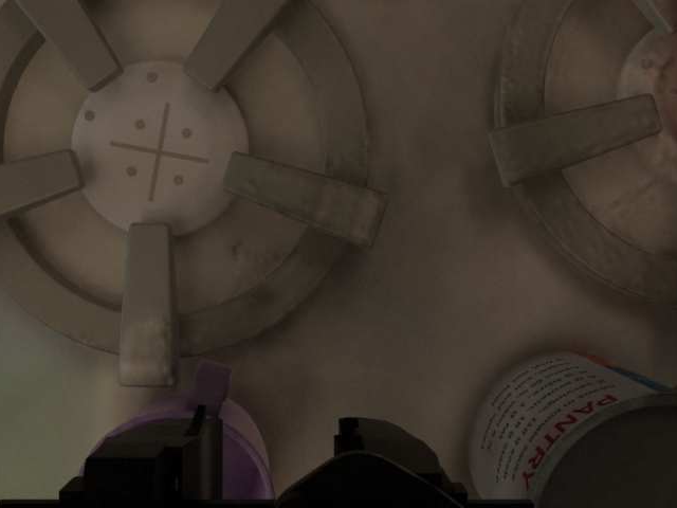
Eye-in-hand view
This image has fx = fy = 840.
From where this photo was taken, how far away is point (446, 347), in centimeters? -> 26.7 cm
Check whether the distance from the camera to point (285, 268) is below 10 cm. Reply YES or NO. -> NO
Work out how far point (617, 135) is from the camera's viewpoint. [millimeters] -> 243 mm
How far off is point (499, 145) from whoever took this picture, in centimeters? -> 24.3 cm
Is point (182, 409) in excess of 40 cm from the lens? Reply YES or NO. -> NO
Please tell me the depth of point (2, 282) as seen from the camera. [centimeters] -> 25.4 cm
